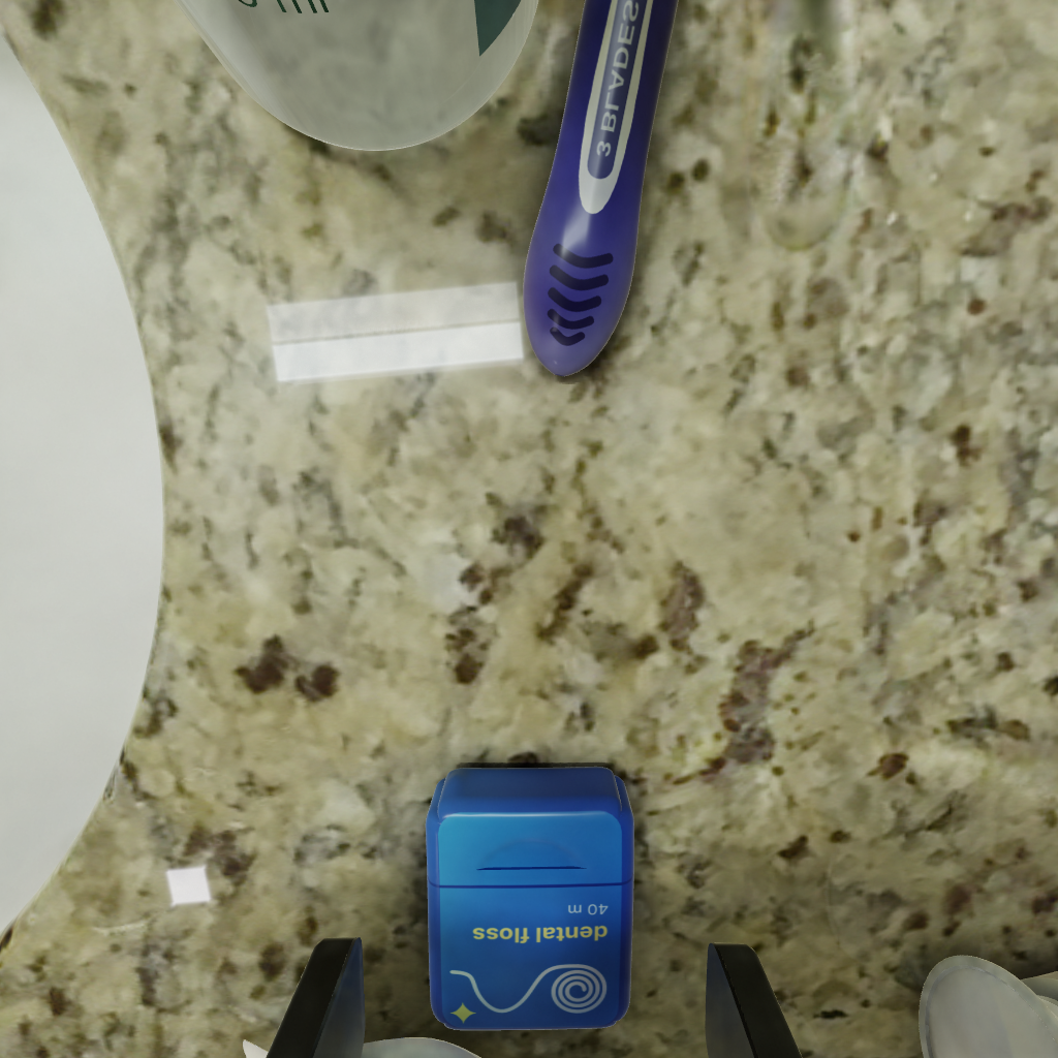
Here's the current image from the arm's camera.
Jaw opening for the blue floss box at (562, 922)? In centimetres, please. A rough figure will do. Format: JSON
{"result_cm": 4}
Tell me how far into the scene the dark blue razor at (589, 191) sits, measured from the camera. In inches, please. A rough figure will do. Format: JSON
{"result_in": 3}
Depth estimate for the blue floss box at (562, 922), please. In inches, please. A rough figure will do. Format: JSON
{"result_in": 4}
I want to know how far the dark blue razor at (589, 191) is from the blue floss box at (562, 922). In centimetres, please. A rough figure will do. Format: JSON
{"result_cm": 13}
